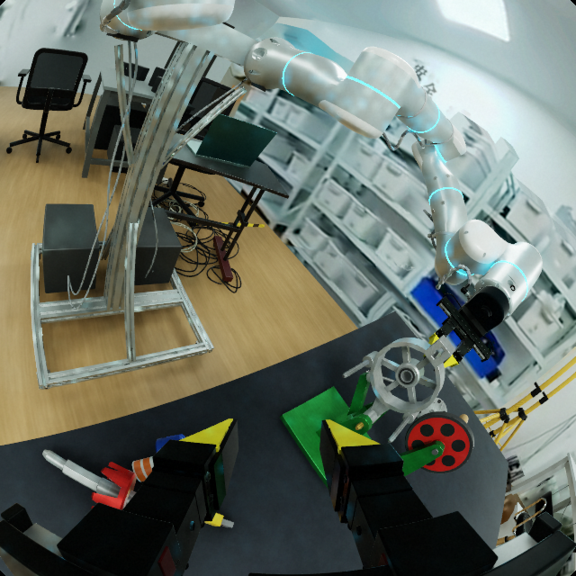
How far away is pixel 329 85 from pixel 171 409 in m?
0.62

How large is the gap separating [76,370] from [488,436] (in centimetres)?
141.6

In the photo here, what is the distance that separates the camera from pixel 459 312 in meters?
0.43

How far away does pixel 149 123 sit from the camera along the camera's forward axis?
0.59m

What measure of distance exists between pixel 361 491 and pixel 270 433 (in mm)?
324

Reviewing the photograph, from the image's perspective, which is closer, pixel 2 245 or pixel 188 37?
pixel 188 37

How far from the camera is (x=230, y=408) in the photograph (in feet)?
1.15

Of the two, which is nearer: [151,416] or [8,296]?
[151,416]

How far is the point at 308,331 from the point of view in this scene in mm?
1832

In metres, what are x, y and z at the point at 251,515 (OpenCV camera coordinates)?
(-0.043, 0.269, 0.250)

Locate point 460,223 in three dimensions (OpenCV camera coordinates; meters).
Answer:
(0.430, -0.160, 0.588)

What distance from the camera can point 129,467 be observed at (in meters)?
0.22

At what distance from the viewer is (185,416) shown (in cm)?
30.7

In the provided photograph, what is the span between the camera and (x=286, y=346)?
1625mm

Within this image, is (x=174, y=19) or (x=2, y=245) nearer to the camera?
(x=174, y=19)

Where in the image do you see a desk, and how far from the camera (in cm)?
[257, 174], 138.6 cm

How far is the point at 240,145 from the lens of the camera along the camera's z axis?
3.908 feet

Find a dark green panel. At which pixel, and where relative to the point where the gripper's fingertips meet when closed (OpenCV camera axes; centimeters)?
(228,148), offset (-27.8, -72.9, 104.5)

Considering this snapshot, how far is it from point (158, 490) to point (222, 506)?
26.5 centimetres

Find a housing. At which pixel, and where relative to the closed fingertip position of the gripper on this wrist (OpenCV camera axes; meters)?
[408, 381], offset (0.155, 0.047, 0.189)
